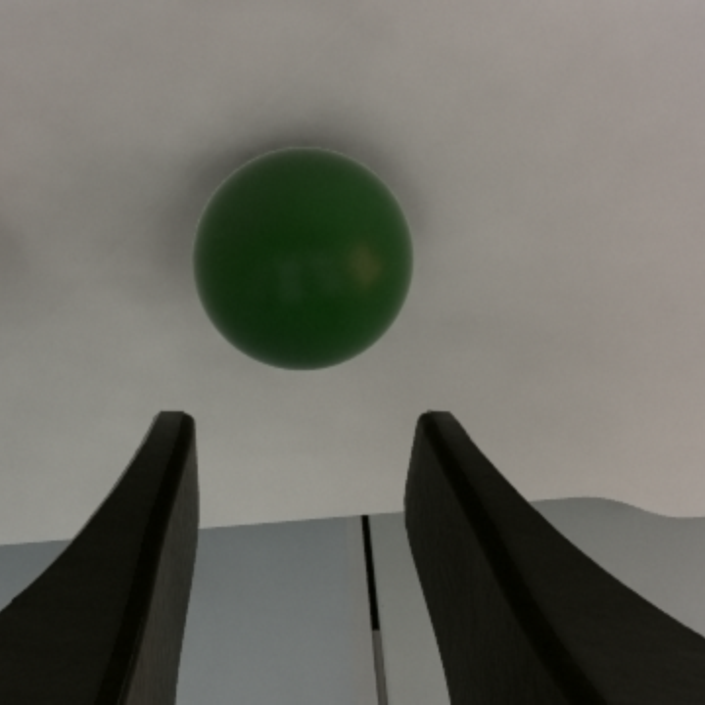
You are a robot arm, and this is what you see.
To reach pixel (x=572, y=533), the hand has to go right.
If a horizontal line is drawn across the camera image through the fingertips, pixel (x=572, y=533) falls below it.
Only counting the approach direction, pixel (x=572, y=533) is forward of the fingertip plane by 5 inches.
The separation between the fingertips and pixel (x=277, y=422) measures 4 inches.
